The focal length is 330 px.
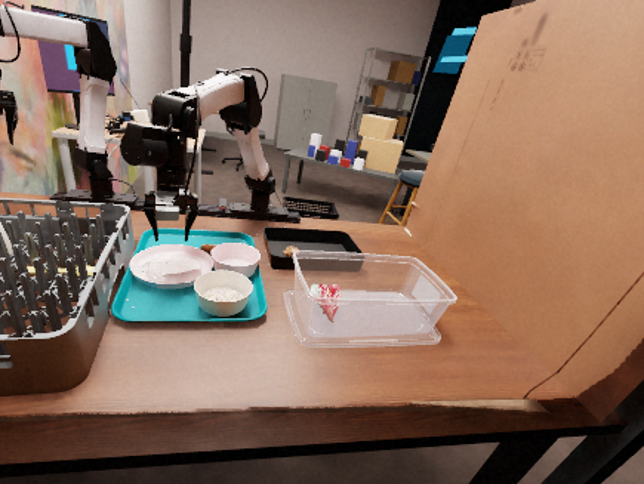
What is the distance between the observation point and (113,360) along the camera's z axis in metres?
0.497

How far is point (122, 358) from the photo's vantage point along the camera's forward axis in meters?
0.503

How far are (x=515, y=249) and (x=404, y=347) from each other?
0.373 m

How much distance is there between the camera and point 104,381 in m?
0.459

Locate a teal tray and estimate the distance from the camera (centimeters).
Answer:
[162,310], 62.4 centimeters

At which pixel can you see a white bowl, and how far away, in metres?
(239,281), 0.717 metres

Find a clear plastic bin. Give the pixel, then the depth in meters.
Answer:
(364, 283), 0.826 meters

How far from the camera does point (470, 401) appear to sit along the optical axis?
1.942 ft

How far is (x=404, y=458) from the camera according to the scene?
1249mm

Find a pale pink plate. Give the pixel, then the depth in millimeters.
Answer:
(168,250), 815 millimeters

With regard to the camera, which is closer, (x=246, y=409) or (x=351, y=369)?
(x=246, y=409)

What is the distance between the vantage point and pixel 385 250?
43.91 inches

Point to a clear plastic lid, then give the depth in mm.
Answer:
(419, 339), 710 mm

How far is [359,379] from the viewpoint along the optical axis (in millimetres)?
581

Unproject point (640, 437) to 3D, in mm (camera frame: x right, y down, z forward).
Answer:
(568, 365, 646)

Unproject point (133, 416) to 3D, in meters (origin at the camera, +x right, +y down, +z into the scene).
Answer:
(-0.271, 0.250, 0.421)

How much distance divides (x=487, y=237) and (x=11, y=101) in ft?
3.888

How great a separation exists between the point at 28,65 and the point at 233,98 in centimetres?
146.9

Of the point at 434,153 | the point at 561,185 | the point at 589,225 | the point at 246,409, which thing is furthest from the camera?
the point at 434,153

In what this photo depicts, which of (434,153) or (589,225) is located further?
(434,153)

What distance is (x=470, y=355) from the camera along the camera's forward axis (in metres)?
0.710

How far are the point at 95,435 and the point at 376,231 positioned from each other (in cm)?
103.6
